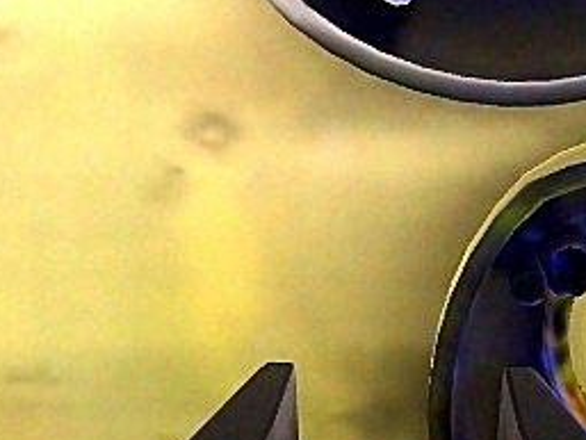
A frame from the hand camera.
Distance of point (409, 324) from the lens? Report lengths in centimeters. 14.5 cm.
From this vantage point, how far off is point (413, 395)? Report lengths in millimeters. 147 mm.
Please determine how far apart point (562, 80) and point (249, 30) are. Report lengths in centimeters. 4.7 cm.
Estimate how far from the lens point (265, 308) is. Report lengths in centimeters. 14.7 cm.
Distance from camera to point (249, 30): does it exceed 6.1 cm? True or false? True.
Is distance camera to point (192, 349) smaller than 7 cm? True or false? False.
